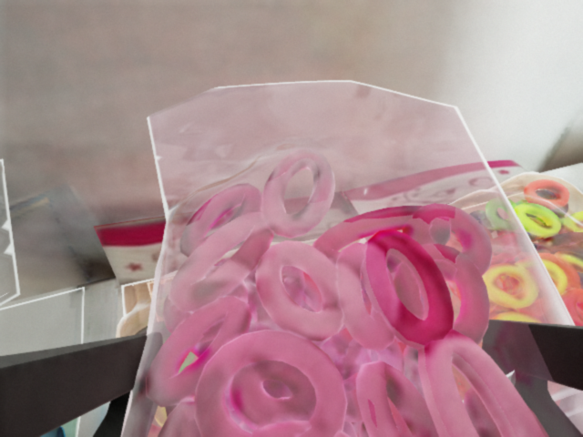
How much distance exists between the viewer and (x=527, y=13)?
174 millimetres

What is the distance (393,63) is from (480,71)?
0.184 ft

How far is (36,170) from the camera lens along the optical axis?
0.495 ft

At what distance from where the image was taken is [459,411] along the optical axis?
0.059 m

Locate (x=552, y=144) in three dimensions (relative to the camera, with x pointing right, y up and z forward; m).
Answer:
(0.187, 0.053, 0.256)

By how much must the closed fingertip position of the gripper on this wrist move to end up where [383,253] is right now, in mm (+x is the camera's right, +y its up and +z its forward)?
(13, 25, -9)

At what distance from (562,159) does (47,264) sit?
1.159 feet

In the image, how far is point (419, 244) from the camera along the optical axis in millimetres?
81

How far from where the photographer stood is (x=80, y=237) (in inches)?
7.14

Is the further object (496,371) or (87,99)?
(87,99)

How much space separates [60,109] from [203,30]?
6.3cm

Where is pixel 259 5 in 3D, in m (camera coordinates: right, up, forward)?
(-0.012, 0.080, 0.134)

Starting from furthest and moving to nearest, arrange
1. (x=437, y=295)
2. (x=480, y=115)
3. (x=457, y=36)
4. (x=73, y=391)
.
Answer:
(x=480, y=115) > (x=457, y=36) > (x=437, y=295) > (x=73, y=391)

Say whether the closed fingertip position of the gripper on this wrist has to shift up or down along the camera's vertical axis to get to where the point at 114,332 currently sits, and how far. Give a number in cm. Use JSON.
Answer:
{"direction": "down", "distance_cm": 1.9}

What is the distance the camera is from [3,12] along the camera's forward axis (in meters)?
0.113

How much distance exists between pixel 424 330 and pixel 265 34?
12.5 centimetres

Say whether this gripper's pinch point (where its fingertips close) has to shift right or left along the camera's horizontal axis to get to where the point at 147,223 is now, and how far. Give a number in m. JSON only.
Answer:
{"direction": "left", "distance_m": 0.077}

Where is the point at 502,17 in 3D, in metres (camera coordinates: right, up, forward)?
(0.101, 0.096, 0.171)

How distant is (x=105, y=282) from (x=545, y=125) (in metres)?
0.285

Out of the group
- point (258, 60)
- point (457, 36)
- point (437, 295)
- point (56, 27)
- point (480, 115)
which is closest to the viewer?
point (437, 295)

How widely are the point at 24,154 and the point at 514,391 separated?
177 mm

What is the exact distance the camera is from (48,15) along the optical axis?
0.117 metres

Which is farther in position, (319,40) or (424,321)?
(319,40)

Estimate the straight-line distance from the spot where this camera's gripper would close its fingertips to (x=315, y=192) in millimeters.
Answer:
41

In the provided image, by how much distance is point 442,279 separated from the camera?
0.075 metres

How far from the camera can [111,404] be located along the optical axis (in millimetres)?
73

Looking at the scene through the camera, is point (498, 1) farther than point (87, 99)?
Yes
